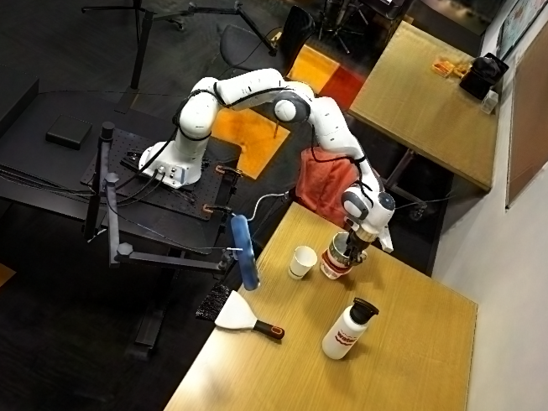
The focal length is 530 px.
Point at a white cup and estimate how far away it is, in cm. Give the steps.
Position in the image: (297, 268)
Opposite edges: (288, 273), (312, 249)
Apparent span = √((312 − 288)² + (273 − 249)²) = 34 px
Physical span ≈ 12.3 cm
Depth = focal length × physical span ÷ apparent span = 530 × 12.3 ÷ 34 = 191.7 cm
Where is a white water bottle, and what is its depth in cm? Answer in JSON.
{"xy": [348, 332], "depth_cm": 170.4}
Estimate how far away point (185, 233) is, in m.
1.866
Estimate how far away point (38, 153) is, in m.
1.854
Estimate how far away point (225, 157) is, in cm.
221.1
